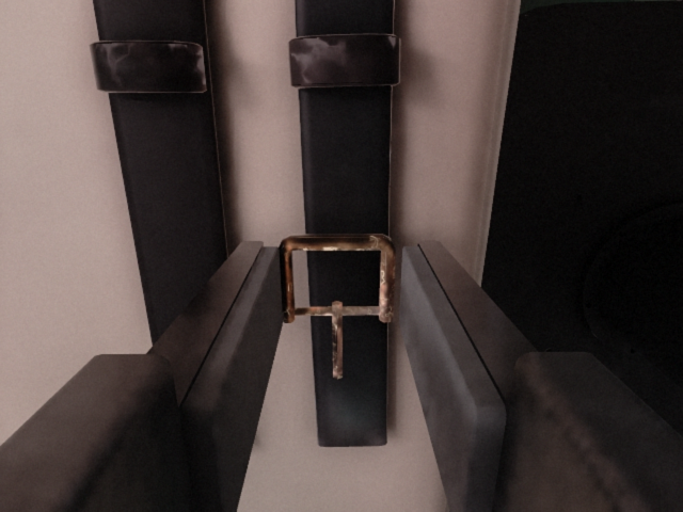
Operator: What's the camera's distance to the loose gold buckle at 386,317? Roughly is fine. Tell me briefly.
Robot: The loose gold buckle at 386,317 lies at roughly 4 inches from the camera.
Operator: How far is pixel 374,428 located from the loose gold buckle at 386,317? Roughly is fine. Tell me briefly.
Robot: From pixel 374,428 to the loose gold buckle at 386,317 it is 2 inches.
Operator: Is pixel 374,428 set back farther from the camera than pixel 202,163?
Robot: yes
